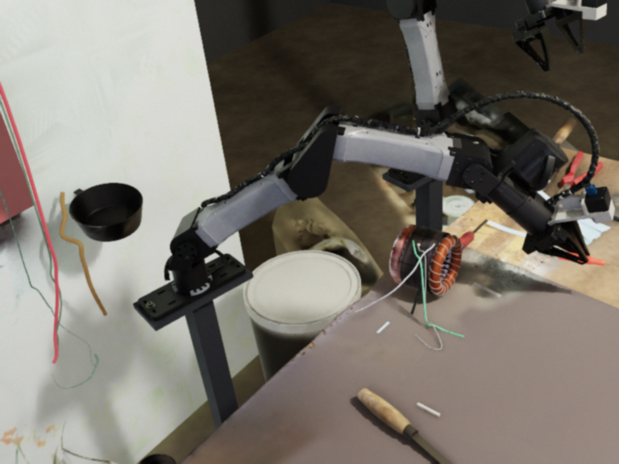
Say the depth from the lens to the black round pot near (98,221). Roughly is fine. Around 144 cm.
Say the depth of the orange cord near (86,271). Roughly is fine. Around 142 cm.
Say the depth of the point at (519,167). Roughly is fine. Around 106 cm.
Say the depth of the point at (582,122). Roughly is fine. Around 100 cm.
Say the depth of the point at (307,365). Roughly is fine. Around 112 cm.
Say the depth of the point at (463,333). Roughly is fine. Around 114 cm.
